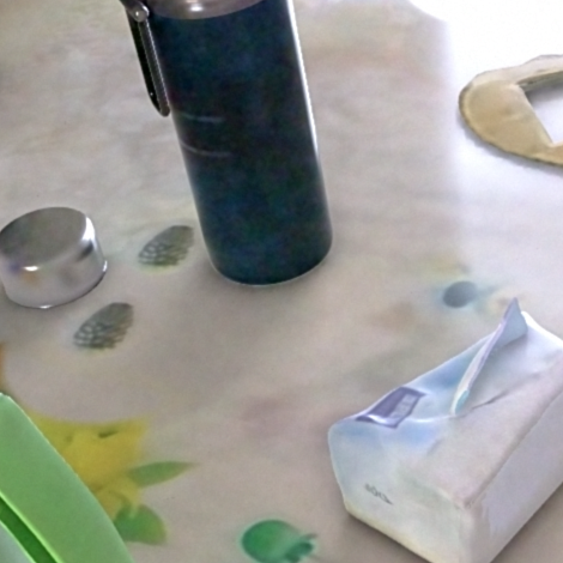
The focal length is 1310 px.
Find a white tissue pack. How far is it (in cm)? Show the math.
Position in the image: (442, 488)
Edge pixels: (378, 530), (554, 335)
Apparent size = √((554 - 378)² + (530 - 335)²) = 263 px
True size ≈ 13.5 cm
Depth = focal length · true size / apparent size = 1310 · 13.5 / 263 = 67.2 cm
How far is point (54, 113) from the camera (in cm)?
105.9
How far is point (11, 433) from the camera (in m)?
0.345
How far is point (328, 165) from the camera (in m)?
0.942
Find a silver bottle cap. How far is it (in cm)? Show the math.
Position in the image: (24, 250)
Edge pixels: (0, 276), (98, 239)
Apparent size = √((98 - 0)² + (276 - 239)²) = 105 px
True size ≈ 6.9 cm
Depth = focal length · true size / apparent size = 1310 · 6.9 / 105 = 86.1 cm
